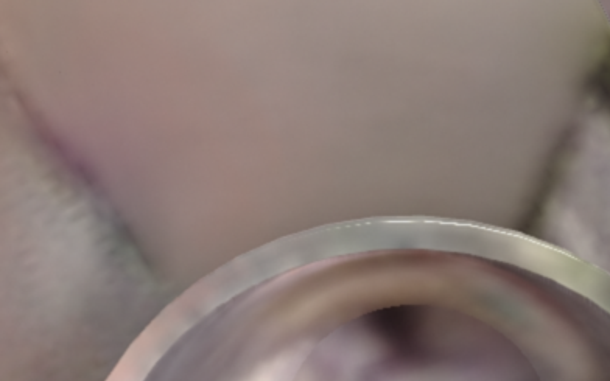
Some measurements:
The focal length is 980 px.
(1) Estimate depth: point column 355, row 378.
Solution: 232 millimeters.
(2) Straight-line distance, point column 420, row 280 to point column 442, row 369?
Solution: 25 millimeters.
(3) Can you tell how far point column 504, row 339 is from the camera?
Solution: 225 millimeters.
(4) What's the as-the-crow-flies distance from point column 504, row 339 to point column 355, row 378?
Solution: 36 millimeters.
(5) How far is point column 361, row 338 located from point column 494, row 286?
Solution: 35 millimeters.
